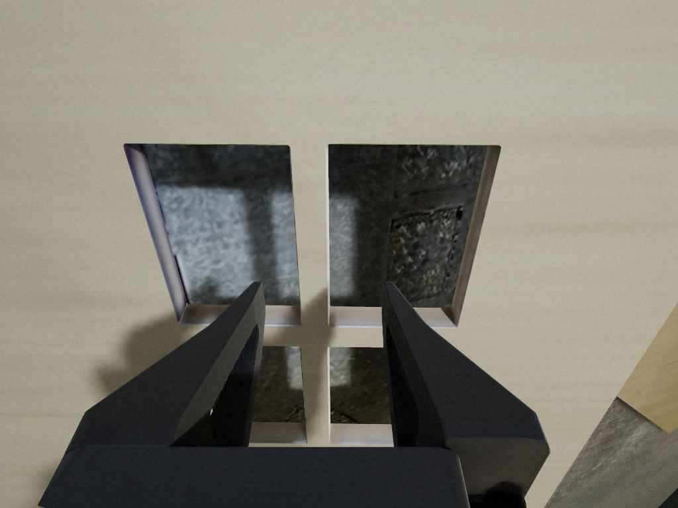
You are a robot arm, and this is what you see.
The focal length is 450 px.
From the camera's point of view, is the surface at (426, 290) more than 11 inches away? Return a boolean.

true

How far away does the surface at (270, 243) sit from the point where this was shot?

~11.9 inches

Estimate depth: the surface at (171, 317).

~8.4 inches

What is the Euclidean distance between the surface at (85, 35) and the surface at (270, 243)?

~7.0 inches

Quick one: depth of the surface at (397, 328)?

~4.9 inches

Find the distance between the surface at (39, 233) and the camera.

~7.2 inches

